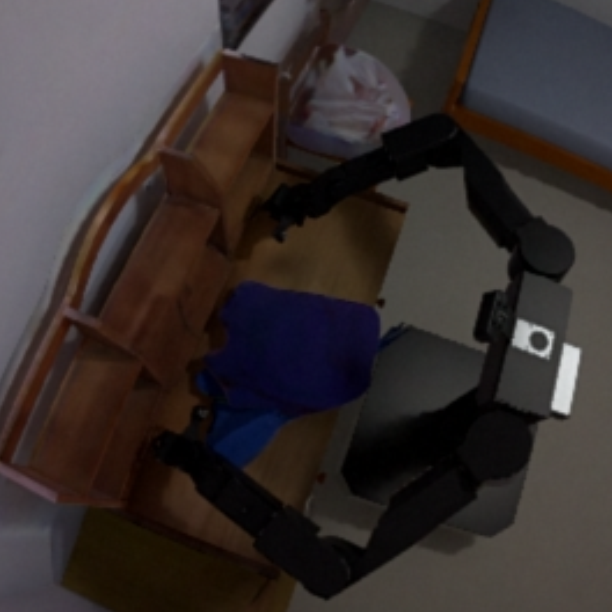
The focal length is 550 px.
<question>Tell me the distance from the camera to the dark blue garment @ (297, 369).</question>
<answer>Somewhere near 115.3 cm.</answer>
<question>the depth at the bright blue cloth @ (228, 439)?</question>
<answer>111.7 cm, roughly.</answer>
<question>Estimate how far from the lens pixel (504, 311) is.</question>
<answer>89.3 cm, roughly.</answer>
<question>Say the depth of pixel (399, 381).</question>
<answer>Estimated at 178.1 cm.</answer>
